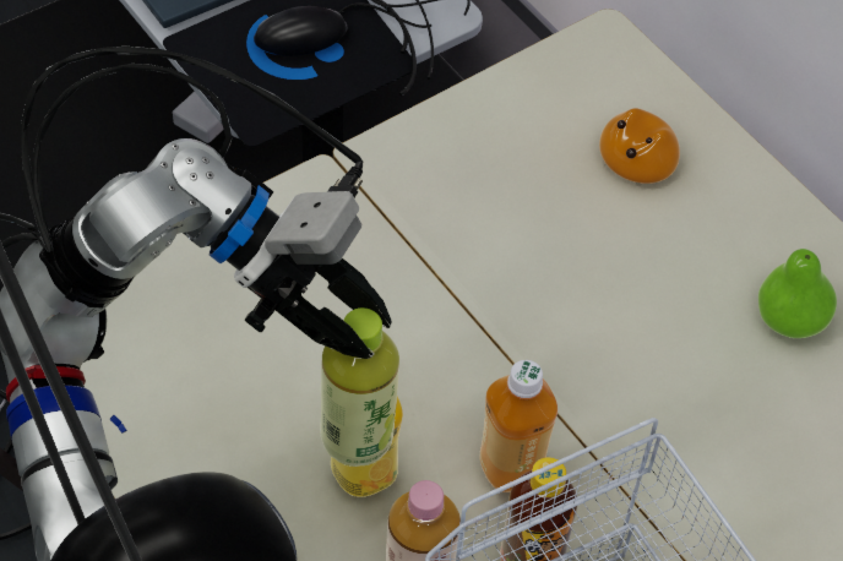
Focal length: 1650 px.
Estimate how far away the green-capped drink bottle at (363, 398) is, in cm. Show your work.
Real size ≈ 5.8 cm
Edge pixels: (321, 397), (396, 399)
Size in the image = √((396 - 321)² + (399 - 397)²) = 75 px
Distance = focal length × real size / size in the image = 1650 × 5.8 / 75 = 127.6 cm
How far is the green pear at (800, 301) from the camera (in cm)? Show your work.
Real size ≈ 7.7 cm
Edge pixels: (773, 269), (824, 328)
Size in the image = √((824 - 773)² + (328 - 269)²) = 78 px
Distance = focal length × real size / size in the image = 1650 × 7.7 / 78 = 162.9 cm
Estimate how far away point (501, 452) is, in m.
1.489
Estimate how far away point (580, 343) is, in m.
1.651
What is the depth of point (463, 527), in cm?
128.9
